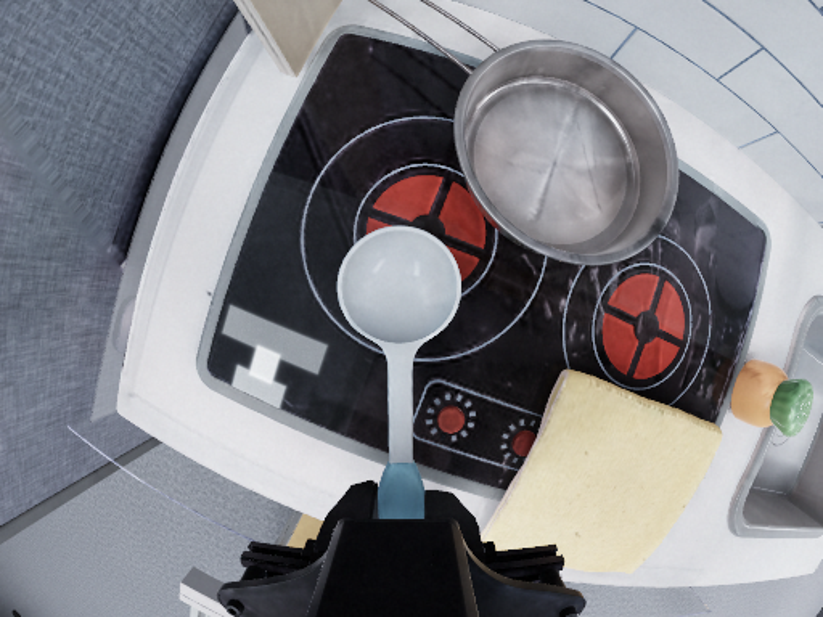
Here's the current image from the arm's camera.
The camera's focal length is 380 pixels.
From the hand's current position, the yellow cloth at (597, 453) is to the right.
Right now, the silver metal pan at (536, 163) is 16 centimeters from the gripper tips.
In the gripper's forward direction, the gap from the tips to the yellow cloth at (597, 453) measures 1 centimeter.
